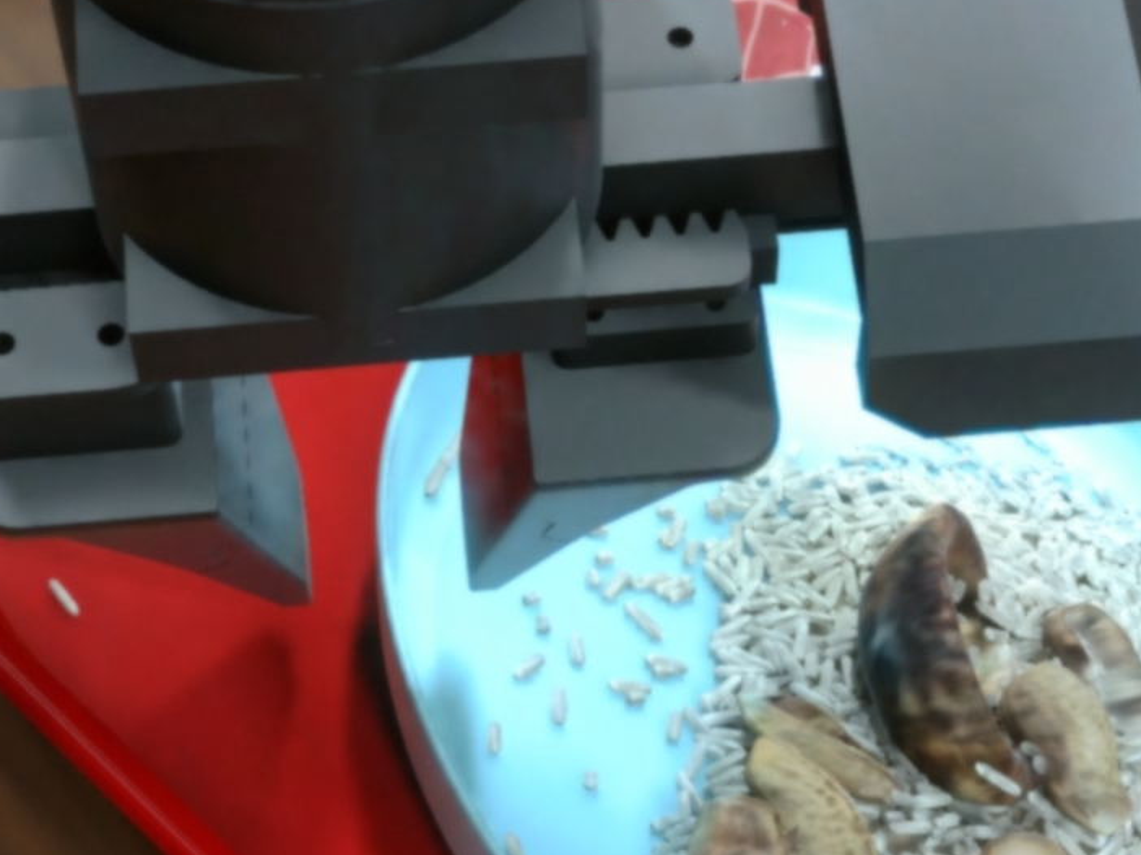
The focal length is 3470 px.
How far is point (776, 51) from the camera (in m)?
0.59
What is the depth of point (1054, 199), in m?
0.37
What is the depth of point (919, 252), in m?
0.37
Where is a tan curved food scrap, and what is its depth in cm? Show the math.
Pixel: (1041, 711)
Opposite edges: (1025, 671), (1123, 827)
Size in pixels = sqrt((1123 - 1025)^2 + (827 - 671)^2) = 184 px
True size ≈ 2.7 cm
Depth = focal length * true size / size in pixels = 3470 * 2.7 / 184 = 50.9 cm
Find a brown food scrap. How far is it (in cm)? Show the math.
Pixel: (920, 607)
Opposite edges: (896, 536), (991, 806)
Size in pixels = sqrt((991 - 896)^2 + (806 - 536)^2) = 286 px
True size ≈ 4.1 cm
Depth = focal length * true size / size in pixels = 3470 * 4.1 / 286 = 49.7 cm
